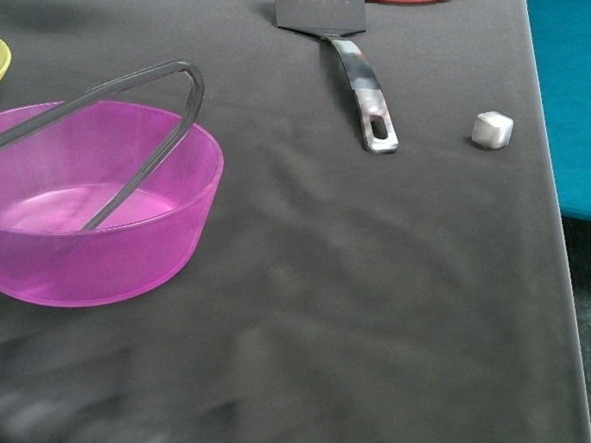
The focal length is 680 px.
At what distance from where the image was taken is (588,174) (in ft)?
3.63

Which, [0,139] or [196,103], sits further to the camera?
[196,103]

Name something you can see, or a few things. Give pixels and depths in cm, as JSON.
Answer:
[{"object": "spatula", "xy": [370, 96], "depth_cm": 44.4}, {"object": "small white die", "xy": [490, 134], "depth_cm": 41.9}]

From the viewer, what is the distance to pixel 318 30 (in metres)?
0.59

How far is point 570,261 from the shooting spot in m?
1.35

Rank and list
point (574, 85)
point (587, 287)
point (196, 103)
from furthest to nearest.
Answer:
point (587, 287) > point (574, 85) > point (196, 103)

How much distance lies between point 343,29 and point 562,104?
0.61 meters

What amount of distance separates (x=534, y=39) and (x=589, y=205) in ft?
0.94

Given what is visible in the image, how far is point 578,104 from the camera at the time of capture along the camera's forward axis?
108.3 centimetres

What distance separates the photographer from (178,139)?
0.30 m

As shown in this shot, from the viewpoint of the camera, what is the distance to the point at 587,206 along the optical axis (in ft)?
3.68

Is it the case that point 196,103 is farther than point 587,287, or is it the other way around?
point 587,287

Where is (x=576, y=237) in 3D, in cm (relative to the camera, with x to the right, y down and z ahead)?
(58.8, 3.2, 143.5)

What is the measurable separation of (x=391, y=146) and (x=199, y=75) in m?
0.15

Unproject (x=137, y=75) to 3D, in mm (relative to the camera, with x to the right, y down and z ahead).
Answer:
(-65, -60, 278)

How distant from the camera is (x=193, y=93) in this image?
295 mm

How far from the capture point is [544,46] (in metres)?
1.07

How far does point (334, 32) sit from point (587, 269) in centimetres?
94.9
